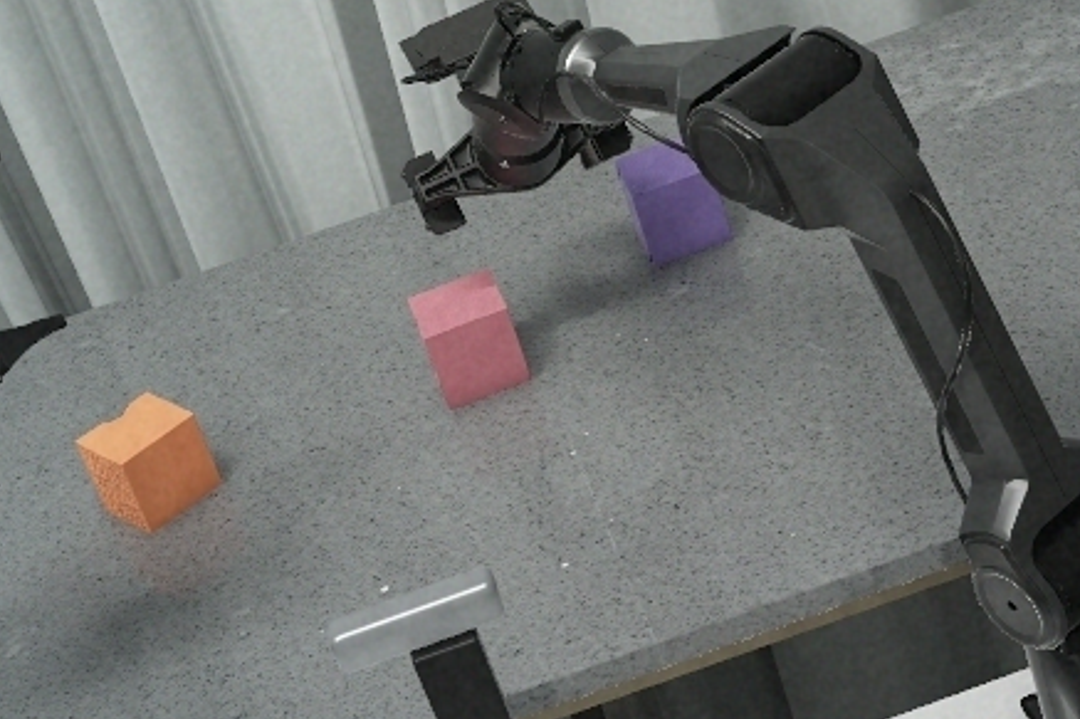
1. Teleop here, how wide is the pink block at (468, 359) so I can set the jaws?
6 centimeters
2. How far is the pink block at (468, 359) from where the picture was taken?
180 centimeters
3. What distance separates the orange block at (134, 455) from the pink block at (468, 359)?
23 centimeters
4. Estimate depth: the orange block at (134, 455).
176 centimeters
